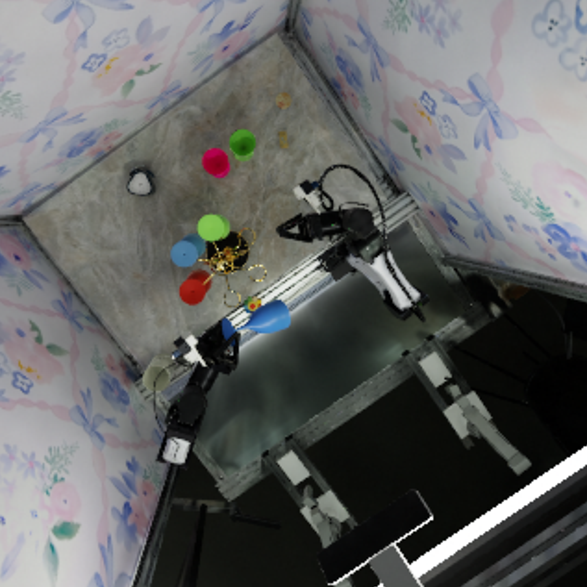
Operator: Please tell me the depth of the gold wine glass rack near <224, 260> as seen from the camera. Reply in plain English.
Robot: Depth: 108 cm.
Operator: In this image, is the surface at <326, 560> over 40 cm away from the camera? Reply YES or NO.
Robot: YES
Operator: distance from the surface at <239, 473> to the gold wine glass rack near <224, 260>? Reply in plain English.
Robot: About 93 cm.
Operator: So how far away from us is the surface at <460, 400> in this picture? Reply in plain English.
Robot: It's 137 cm away.
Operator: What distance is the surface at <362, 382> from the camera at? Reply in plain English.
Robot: Depth: 153 cm.
